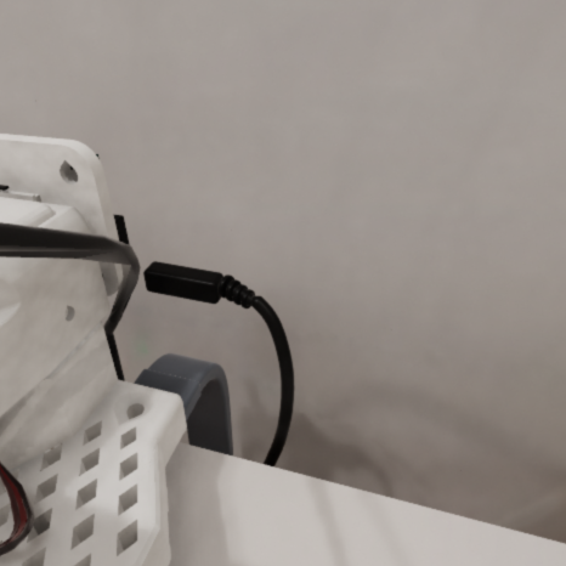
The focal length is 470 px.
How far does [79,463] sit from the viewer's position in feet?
0.368

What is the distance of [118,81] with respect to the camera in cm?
17.9

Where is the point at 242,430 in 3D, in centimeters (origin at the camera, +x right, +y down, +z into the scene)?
(-2.5, 9.0, 28.1)

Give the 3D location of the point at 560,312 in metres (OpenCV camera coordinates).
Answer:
(0.105, 0.012, 0.184)

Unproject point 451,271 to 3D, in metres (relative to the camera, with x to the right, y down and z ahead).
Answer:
(0.065, -0.004, 0.186)

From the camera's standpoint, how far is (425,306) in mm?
198

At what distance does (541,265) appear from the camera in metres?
0.175

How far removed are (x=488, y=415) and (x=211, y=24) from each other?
0.659 ft

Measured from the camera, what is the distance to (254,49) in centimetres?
16.0

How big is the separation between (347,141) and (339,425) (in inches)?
6.05

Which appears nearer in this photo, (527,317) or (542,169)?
(542,169)

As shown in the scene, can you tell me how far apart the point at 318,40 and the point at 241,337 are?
0.138 m

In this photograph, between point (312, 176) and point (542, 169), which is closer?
point (542, 169)

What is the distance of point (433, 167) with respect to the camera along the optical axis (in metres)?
0.166

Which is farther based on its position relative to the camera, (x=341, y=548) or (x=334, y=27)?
(x=334, y=27)

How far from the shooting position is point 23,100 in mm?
195

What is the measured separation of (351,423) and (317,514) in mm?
115

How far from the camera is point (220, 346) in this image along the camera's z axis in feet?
0.806

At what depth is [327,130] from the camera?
169 mm

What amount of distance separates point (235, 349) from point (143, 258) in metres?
0.066

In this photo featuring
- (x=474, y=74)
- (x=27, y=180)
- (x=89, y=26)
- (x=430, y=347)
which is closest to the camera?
(x=27, y=180)

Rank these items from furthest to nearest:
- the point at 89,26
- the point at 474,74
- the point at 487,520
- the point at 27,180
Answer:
the point at 487,520 → the point at 89,26 → the point at 474,74 → the point at 27,180

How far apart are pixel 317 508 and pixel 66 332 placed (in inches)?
3.51
